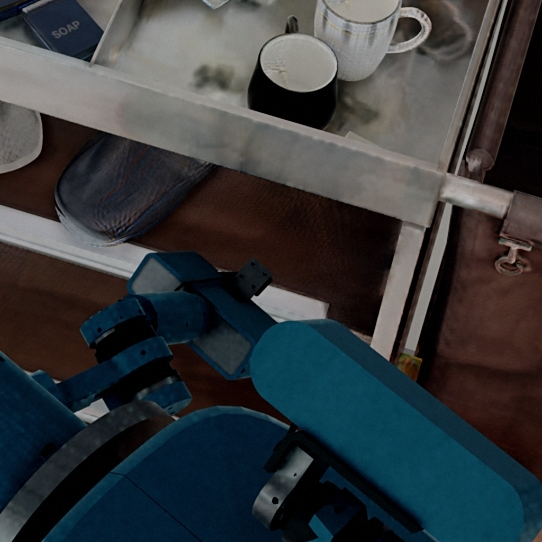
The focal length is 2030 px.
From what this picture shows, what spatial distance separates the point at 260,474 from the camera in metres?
1.122

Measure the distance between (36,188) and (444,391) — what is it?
482 mm

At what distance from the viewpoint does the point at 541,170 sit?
240.3 centimetres

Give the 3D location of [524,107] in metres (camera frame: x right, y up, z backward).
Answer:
(0.290, 0.187, -2.326)

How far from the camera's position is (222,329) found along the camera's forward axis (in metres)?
1.861

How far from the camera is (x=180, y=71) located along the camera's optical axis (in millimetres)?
1958

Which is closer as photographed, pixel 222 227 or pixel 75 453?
pixel 75 453

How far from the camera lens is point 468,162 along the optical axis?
1.888 metres

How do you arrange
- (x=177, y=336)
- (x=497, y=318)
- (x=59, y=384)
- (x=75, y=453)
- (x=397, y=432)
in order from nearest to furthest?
(x=397, y=432)
(x=75, y=453)
(x=59, y=384)
(x=177, y=336)
(x=497, y=318)

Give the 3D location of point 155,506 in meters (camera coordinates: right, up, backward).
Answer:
(-0.063, -0.128, -1.102)

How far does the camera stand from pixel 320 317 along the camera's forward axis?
2.090 m

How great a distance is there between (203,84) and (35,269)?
1.894 feet

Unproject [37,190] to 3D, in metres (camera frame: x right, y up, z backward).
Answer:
(-0.247, 0.085, -2.147)

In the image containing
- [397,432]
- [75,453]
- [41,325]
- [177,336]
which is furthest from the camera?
[41,325]

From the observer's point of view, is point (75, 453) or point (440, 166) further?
point (440, 166)

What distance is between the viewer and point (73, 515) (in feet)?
3.610

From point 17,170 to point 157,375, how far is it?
1.711 feet

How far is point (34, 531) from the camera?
45.04 inches

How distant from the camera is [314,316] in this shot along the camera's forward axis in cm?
209.0

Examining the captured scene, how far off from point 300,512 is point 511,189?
151.8 cm

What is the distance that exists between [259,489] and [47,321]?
132.4 centimetres

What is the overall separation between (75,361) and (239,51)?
1.814 ft

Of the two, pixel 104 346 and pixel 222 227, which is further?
pixel 222 227
